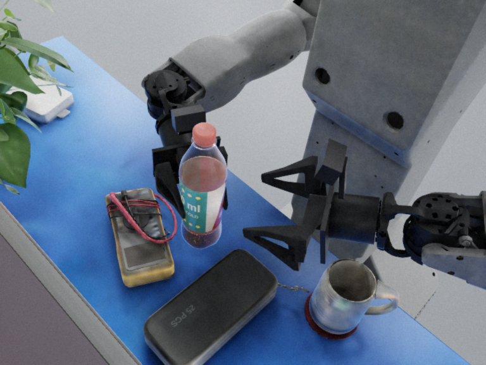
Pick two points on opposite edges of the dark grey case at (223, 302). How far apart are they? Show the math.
Physical size ≈ 21.4 cm
Edges: (153, 351), (270, 271)
Size in the image = sqrt((270 - 153)^2 + (351 - 271)^2) = 142 px
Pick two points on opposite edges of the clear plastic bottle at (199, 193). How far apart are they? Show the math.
Physical size ≈ 5.9 cm
Edges: (180, 193), (224, 193)
Size in the image = 224 - 180 = 44 px
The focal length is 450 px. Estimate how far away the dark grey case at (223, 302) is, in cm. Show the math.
Depth = focal length * physical size / size in the image = 450 * 21.4 / 142 = 67.8 cm
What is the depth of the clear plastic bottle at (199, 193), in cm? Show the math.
Depth = focal length * physical size / size in the image = 450 * 5.9 / 44 = 60.3 cm
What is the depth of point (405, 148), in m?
0.597
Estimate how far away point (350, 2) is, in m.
0.542
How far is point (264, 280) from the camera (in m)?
0.718
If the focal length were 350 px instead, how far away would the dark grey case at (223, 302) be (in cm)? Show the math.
Depth = focal length * physical size / size in the image = 350 * 21.4 / 142 = 52.7 cm
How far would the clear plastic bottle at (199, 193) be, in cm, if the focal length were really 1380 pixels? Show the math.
Depth = focal length * physical size / size in the image = 1380 * 5.9 / 44 = 185.0 cm
